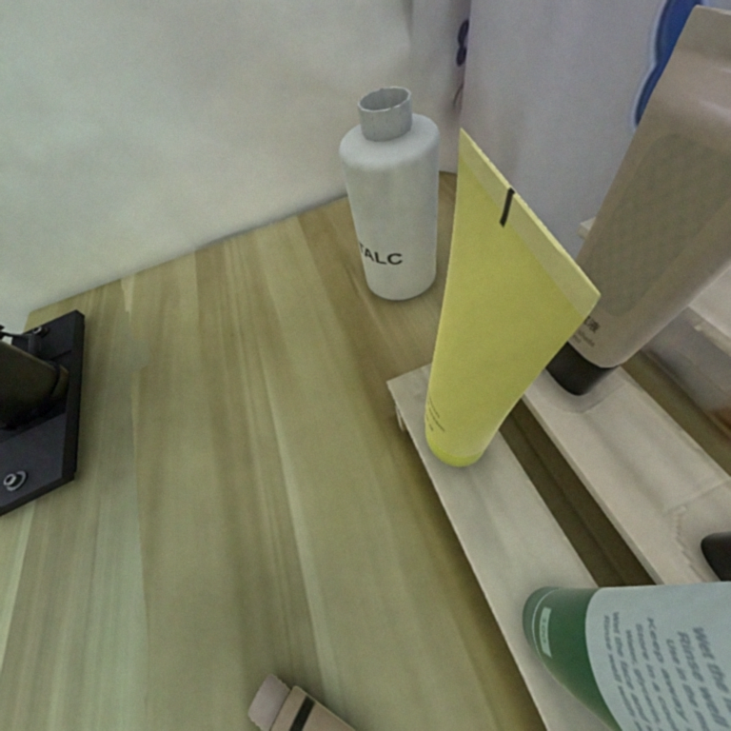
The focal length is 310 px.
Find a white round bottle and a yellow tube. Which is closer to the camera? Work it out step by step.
White round bottle: pixel (396, 182), depth ≈ 20.4 cm
Yellow tube: pixel (523, 271), depth ≈ 6.3 cm
Comparison: 6.3 < 20.4
Closer to the camera: yellow tube
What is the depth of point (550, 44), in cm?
22.1
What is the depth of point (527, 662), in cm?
13.4
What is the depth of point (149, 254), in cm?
39.4
